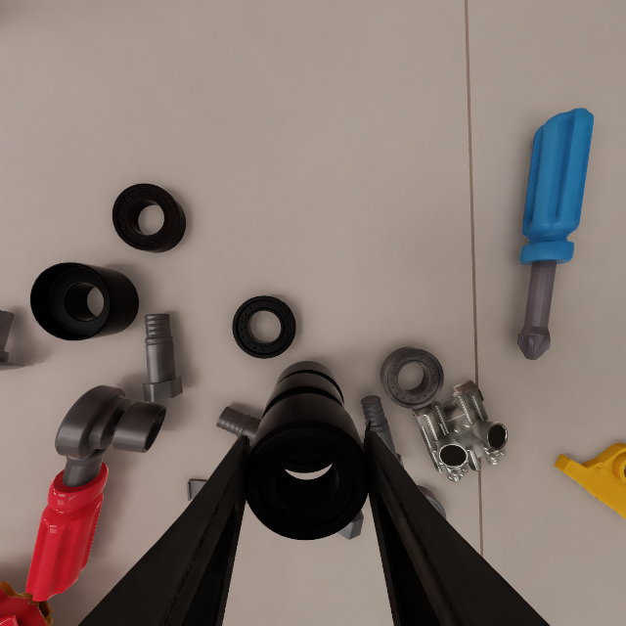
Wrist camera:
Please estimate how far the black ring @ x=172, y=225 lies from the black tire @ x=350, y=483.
It's about 16.6 cm.
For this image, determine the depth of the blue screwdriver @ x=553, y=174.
The depth is 13.5 cm.
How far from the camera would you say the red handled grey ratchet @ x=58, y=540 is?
I'd say 13.0 cm.
